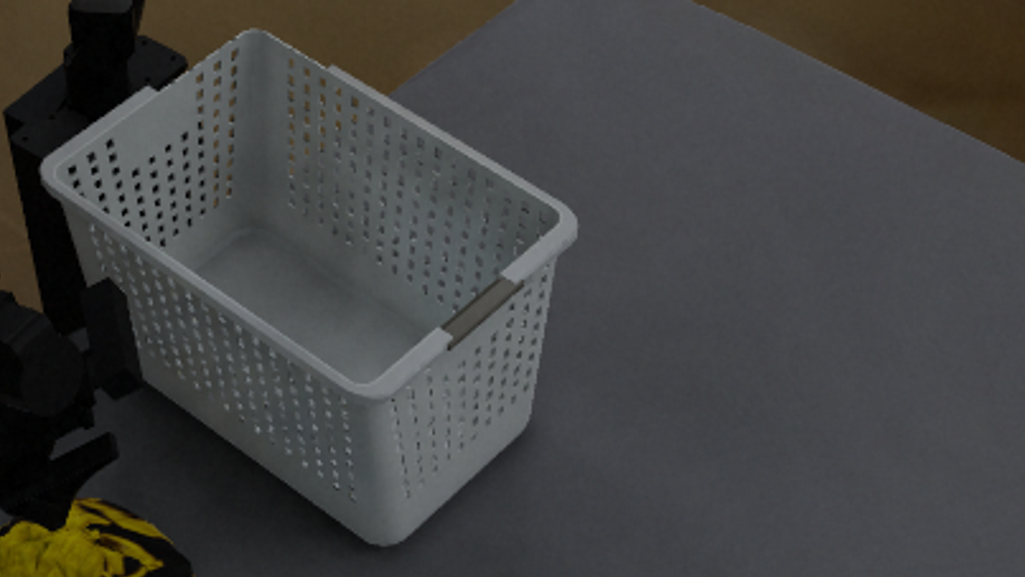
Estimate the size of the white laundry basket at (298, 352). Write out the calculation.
Actual size ~ 43.9 cm
Edges: (109, 113), (528, 419)
Apparent size = sqrt((528 - 109)**2 + (419 - 113)**2) = 519 px
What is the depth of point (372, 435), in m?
1.60
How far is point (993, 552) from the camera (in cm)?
173.4
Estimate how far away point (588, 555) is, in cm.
174.0
